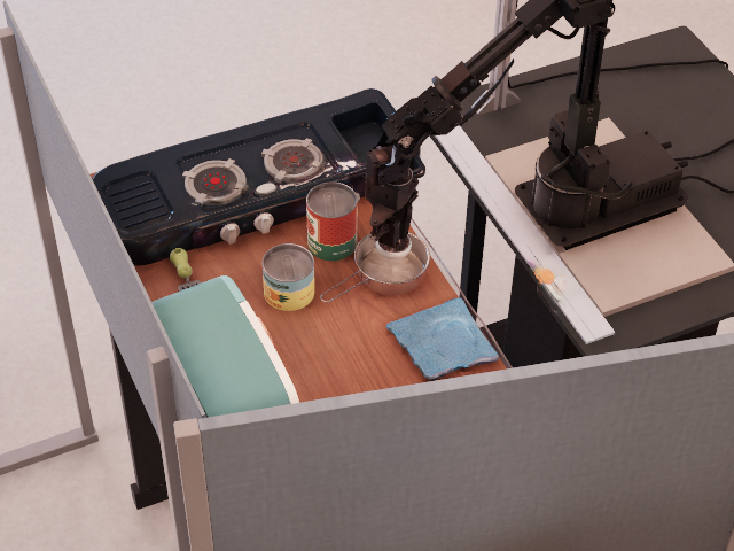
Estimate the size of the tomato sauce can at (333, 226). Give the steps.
Real size ≈ 10.1 cm
Endpoints: (333, 182), (333, 260)
Size in pixels = 260 - 182 = 78 px
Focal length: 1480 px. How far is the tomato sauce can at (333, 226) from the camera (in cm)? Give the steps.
Depth = focal length · real size / size in pixels = 1480 · 10.1 / 78 = 191.6 cm
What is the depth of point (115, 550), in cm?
246.1
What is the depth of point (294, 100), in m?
3.249
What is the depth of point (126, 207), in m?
1.933
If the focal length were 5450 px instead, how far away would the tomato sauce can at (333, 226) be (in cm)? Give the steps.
Depth = focal length · real size / size in pixels = 5450 · 10.1 / 78 = 705.7 cm
